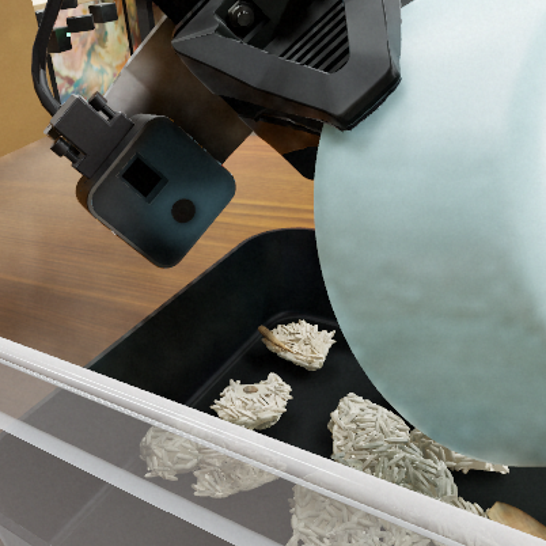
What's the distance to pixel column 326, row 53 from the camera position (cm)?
15.2 centimetres
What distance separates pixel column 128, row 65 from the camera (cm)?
21.6 centimetres
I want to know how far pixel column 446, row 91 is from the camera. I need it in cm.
12.1 centimetres
